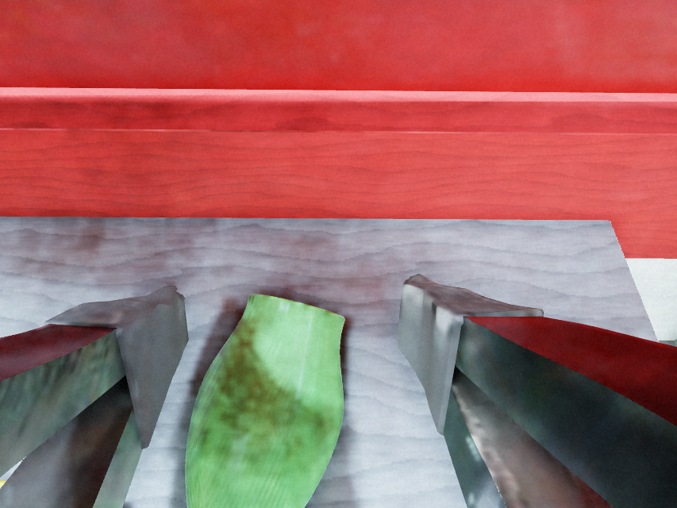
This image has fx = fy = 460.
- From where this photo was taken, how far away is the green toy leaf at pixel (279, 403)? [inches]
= 3.8
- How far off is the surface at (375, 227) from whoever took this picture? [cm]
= 13.2
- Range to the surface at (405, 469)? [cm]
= 10.0
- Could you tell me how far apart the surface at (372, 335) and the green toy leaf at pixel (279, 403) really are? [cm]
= 3.1
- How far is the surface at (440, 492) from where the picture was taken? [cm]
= 9.8
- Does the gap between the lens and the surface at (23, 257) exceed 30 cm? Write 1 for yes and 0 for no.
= 0
